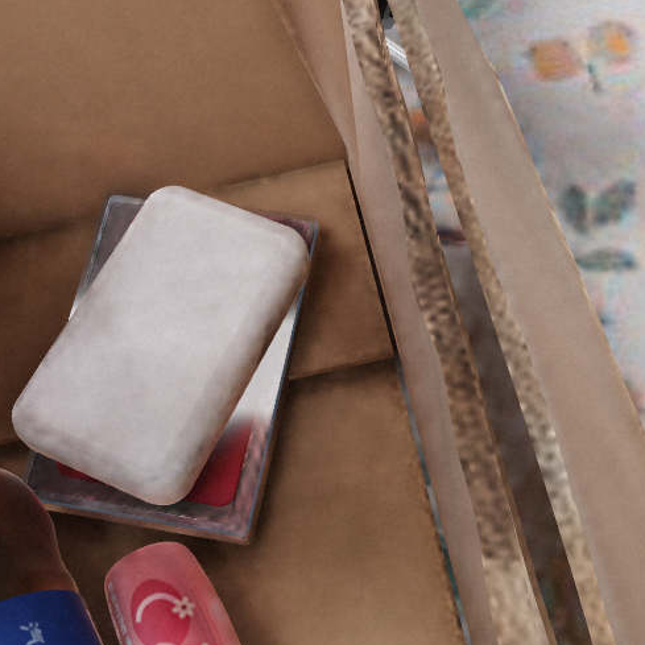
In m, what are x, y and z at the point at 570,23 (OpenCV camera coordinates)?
(0.106, -0.126, 0.427)

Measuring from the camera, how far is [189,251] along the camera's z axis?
0.338m

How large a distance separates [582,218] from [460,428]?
0.768ft

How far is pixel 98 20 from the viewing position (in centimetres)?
31.6

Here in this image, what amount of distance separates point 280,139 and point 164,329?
3.87 inches

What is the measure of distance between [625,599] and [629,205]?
0.224 metres

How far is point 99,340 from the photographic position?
32.5 cm

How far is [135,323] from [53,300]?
2.58 inches

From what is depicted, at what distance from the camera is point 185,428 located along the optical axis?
0.306 metres

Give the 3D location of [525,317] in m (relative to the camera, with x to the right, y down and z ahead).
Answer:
(0.044, -0.001, 0.210)

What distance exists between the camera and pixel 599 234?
0.376 metres

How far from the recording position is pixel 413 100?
0.416 metres

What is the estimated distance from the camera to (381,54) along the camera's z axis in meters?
0.207

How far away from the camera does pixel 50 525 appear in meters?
0.303
